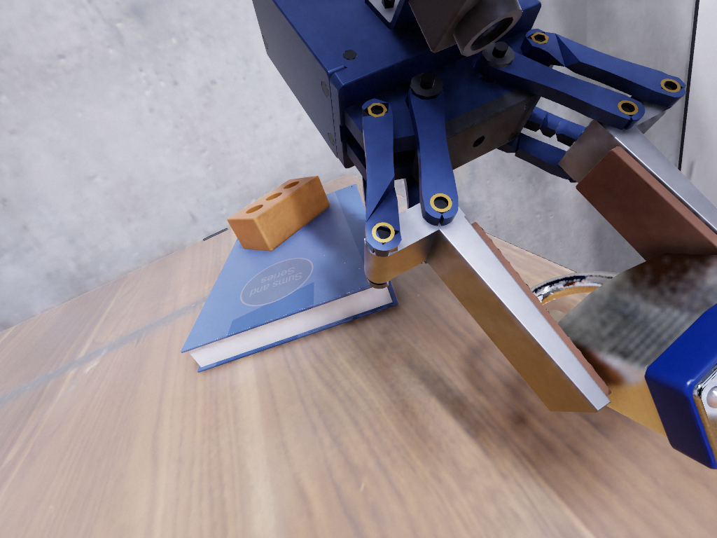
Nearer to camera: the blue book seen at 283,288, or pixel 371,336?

Pixel 371,336

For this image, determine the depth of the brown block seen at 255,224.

About 330 millimetres

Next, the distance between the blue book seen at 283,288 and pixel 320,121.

About 162 millimetres

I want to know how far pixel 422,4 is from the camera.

About 96 millimetres

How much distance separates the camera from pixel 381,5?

About 114 millimetres

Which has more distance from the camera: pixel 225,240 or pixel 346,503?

Pixel 225,240

